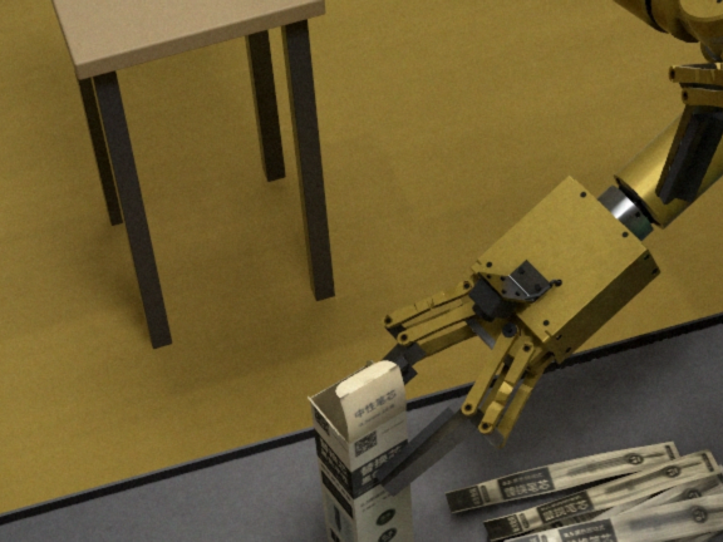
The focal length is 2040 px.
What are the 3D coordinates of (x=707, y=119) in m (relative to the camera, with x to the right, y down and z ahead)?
(0.199, -0.087, 1.169)

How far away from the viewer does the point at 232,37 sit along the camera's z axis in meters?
2.529

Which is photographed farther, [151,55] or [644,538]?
[151,55]

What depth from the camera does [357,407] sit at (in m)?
1.291

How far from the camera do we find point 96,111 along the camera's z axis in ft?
9.624

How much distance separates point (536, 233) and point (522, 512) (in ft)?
0.761

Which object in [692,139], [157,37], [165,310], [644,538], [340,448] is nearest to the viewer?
[692,139]

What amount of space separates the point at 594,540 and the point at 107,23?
4.185 feet

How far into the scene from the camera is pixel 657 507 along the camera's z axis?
1464 mm

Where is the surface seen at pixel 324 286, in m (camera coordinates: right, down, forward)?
(-0.054, 0.023, 2.996)

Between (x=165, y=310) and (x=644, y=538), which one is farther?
(x=165, y=310)

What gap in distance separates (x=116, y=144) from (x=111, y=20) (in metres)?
0.184

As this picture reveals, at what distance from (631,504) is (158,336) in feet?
5.137

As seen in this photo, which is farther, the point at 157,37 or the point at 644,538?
the point at 157,37

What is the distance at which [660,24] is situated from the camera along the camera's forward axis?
4.627 ft

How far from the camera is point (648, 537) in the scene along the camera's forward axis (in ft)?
4.767

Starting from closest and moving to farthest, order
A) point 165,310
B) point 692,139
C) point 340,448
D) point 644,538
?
point 692,139 < point 340,448 < point 644,538 < point 165,310

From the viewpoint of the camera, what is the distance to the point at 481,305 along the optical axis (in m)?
1.339

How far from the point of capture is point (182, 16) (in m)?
2.521

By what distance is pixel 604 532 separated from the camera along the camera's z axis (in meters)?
1.452

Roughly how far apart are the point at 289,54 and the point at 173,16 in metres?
0.170

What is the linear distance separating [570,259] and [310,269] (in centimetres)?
163.2

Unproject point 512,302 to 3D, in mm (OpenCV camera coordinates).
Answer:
(100, 21, 1342)
